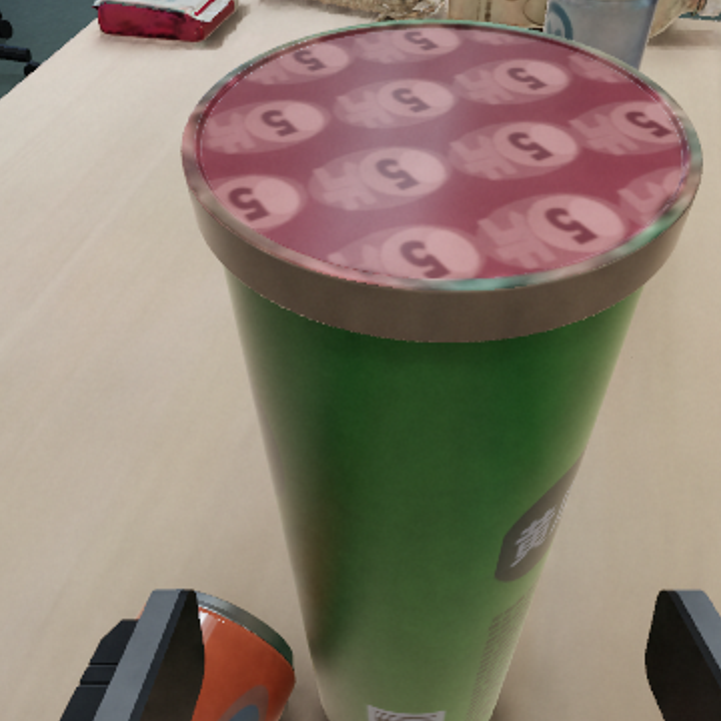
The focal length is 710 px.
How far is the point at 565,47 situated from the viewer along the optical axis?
0.119 m

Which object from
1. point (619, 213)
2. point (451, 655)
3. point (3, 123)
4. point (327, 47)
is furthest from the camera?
point (3, 123)

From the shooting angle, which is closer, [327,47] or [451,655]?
[327,47]

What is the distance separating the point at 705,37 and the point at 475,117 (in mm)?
627

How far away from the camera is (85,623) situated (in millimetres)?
268

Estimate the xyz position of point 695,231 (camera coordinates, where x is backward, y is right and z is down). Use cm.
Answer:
(-42.9, 20.3, -7.7)

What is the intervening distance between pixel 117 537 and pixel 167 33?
478 millimetres

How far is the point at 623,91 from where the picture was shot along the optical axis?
0.355ft

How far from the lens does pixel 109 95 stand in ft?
1.853

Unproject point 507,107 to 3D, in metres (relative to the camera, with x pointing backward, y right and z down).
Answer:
(-0.106, 0.022, -0.036)

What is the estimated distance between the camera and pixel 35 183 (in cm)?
48.3

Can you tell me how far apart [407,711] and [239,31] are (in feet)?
1.973

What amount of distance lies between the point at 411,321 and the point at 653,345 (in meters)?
0.317

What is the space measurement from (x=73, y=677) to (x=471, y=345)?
23.6 cm

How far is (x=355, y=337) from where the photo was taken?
0.289 ft

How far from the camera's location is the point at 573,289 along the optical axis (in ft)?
0.262

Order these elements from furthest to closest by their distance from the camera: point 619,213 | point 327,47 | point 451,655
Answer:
1. point 451,655
2. point 327,47
3. point 619,213

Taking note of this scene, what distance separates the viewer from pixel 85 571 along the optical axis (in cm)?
28.3

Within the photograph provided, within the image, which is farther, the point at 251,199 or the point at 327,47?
the point at 327,47

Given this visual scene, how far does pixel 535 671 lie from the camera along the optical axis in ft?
0.813

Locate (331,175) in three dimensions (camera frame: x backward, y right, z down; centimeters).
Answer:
(-9.4, -0.4, -2.4)

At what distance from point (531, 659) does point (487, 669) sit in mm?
85
